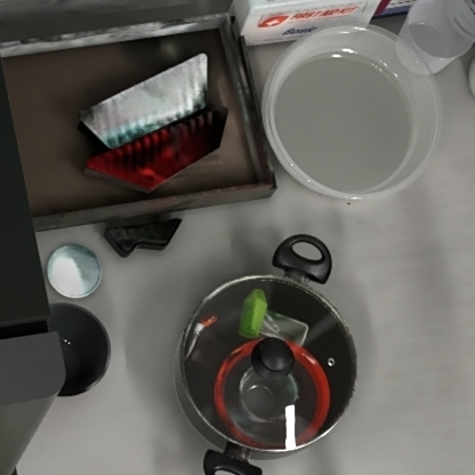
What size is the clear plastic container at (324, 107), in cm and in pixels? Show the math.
Actual size: about 26.7 cm
Edge pixels: (261, 110), (442, 110)
Size in the image = 442 - 261 = 181 px
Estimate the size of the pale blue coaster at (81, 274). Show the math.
Actual size: about 7.7 cm
Edge pixels: (74, 244), (74, 298)
Size in the image = 298 - 244 = 54 px
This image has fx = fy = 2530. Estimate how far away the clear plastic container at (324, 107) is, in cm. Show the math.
Depth = focal length * actual size / size in the image = 2530 * 26.7 / 181 = 373.2 cm
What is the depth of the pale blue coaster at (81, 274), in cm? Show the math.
Depth = focal length * actual size / size in the image = 2530 * 7.7 / 54 = 360.8 cm
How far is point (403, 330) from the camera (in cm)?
359.8
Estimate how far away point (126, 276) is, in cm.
354.8
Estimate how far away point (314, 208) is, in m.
3.618
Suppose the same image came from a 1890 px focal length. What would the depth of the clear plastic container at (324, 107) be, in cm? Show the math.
Depth = focal length * actual size / size in the image = 1890 * 26.7 / 181 = 278.8 cm
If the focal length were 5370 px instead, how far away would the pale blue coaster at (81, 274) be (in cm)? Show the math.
Depth = focal length * actual size / size in the image = 5370 * 7.7 / 54 = 765.7 cm
